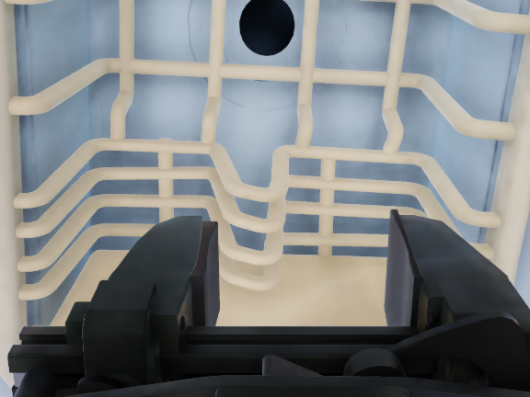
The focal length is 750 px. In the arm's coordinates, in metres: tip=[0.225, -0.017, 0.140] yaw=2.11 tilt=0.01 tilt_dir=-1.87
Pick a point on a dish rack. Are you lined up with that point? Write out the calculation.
Dish rack: at (284, 301)
Going straight down, the gripper lands at: (288, 185)
Error right in the image ≈ -0.001 m
Error up in the image ≈ -0.027 m
Image right, in the arm's axes = (cos(yaw), sin(yaw)) = (cos(2.11), sin(2.11)) = (-0.513, 0.858)
Image up, in the arm's axes = (-sin(yaw), cos(yaw)) = (-0.858, -0.513)
Move = error right × image right + error up × image up = -0.001 × (-0.513, 0.858) + (-0.027) × (-0.858, -0.513) = (0.024, 0.013) m
Target = tip + move = (0.225, -0.017) + (0.024, 0.013) = (0.249, -0.004) m
Distance to move = √(0.024² + 0.013²) = 0.027 m
Lined up (within 0.02 m)? 0.027 ≥ 0.02, so no
